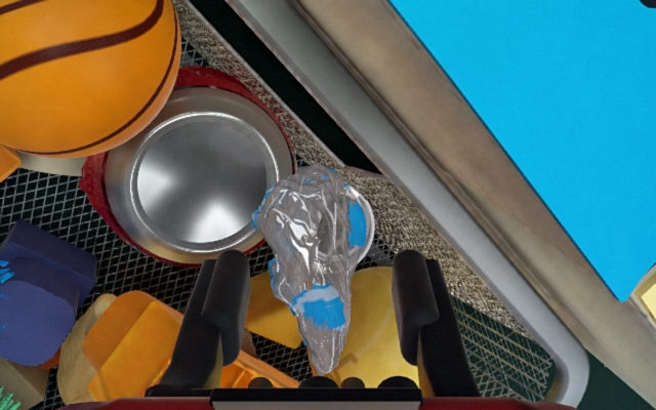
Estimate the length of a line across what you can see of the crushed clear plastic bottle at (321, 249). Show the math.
Actual size ≈ 5.3 cm
Opposite edges: (298, 171), (347, 334)
Size in pixels = sqrt((347 - 298)^2 + (334 - 171)^2) = 170 px
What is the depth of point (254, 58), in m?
0.24
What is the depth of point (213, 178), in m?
0.20
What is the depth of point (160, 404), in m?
0.11
